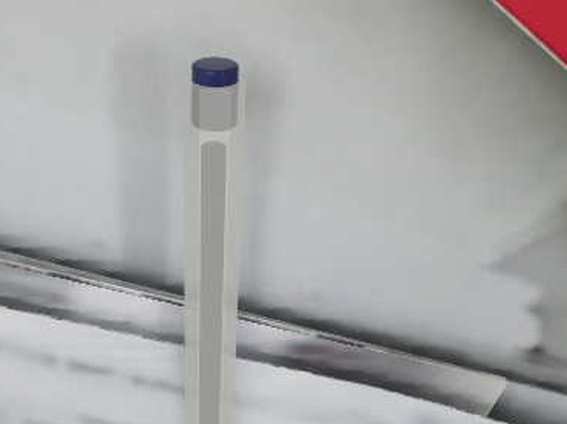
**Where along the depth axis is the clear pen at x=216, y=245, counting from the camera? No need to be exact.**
11 centimetres.

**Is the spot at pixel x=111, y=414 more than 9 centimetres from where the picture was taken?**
Yes.

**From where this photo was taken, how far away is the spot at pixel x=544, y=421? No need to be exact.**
15 centimetres.

